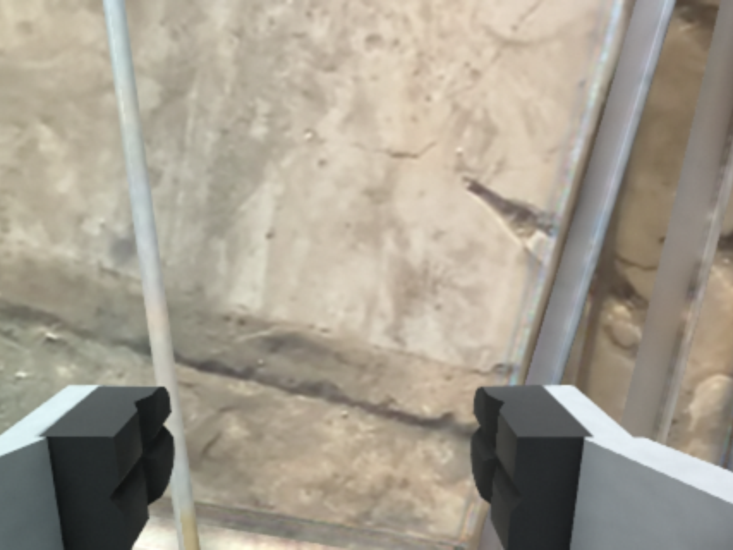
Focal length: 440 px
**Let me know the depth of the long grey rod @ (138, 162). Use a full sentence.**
Seen from the camera, the long grey rod @ (138, 162) lies at a depth of 23.4 centimeters.

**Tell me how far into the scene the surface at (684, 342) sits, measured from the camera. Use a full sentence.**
The distance between the lens and the surface at (684, 342) is 23.4 centimeters.

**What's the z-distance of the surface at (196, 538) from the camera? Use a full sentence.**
From where the picture was taken, the surface at (196, 538) is about 24.4 centimeters away.

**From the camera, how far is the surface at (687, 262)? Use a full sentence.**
From the lens, the surface at (687, 262) is about 23.9 centimeters away.

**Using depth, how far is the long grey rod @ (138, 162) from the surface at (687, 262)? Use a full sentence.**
The vector from the long grey rod @ (138, 162) to the surface at (687, 262) has a length of 29.9 centimeters.

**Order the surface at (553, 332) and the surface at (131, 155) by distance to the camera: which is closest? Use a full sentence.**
Comparing the surface at (553, 332) and the surface at (131, 155), the smaller distance from the camera belongs to the surface at (131, 155).

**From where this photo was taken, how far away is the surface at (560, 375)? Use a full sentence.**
The estimated depth of the surface at (560, 375) from the camera is 26.7 centimeters.

